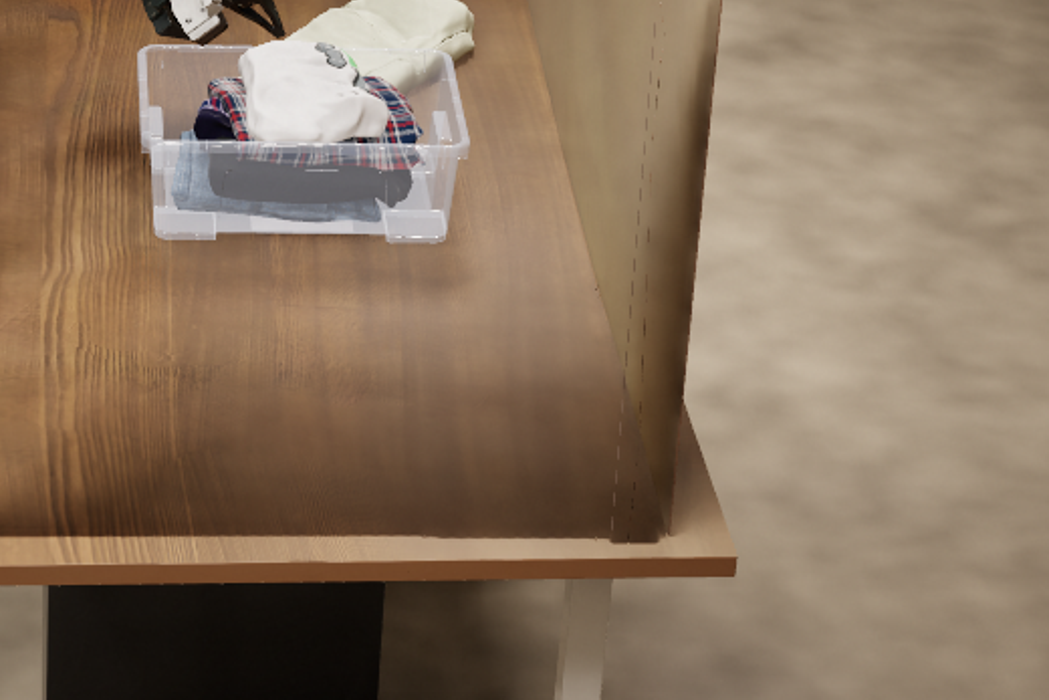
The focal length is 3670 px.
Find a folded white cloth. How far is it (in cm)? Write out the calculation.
Pixel: (281, 101)
Opposite edges: (246, 91), (370, 91)
Apparent span = 370 - 246 = 124 px
Physical span ≈ 14.9 cm
Distance from the camera = focal length × physical span / apparent span = 3670 × 14.9 / 124 = 441.0 cm
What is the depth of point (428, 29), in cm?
483.9
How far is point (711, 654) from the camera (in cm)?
498.7
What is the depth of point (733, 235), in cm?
606.7
